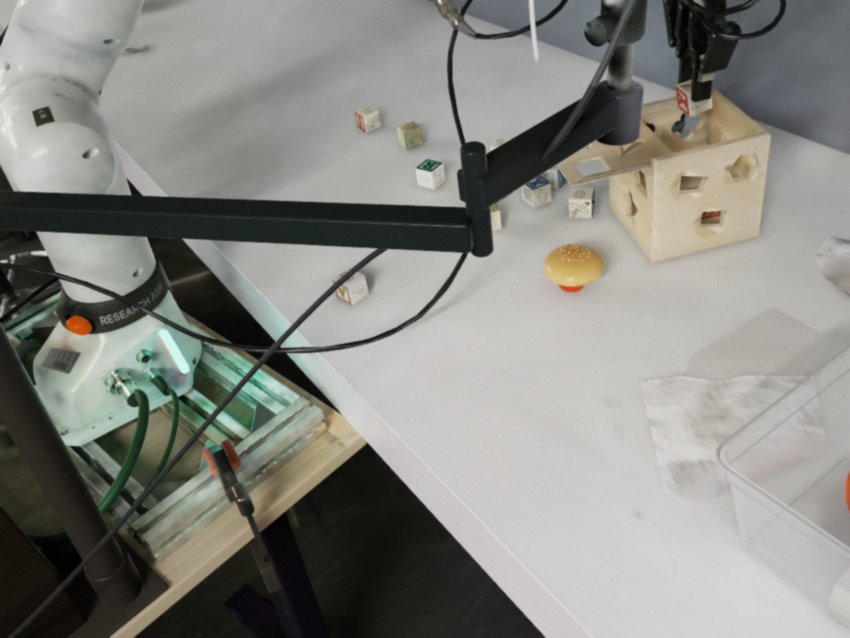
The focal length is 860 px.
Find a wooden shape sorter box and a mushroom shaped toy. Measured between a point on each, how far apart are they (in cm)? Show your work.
Wooden shape sorter box: at (636, 190), depth ≈ 104.9 cm
Mushroom shaped toy: at (565, 260), depth ≈ 100.2 cm
Offset in the image plane ≈ 12.9 cm
Depth offset = 104.9 - 100.2 = 4.7 cm
Total distance = sqrt(offset in the image plane^2 + depth offset^2) = sqrt(12.9^2 + 4.7^2) = 13.7 cm
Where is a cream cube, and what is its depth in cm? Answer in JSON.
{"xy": [581, 204], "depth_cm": 114.1}
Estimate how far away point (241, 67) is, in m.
1.74
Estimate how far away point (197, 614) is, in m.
2.00
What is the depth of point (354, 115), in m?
1.50
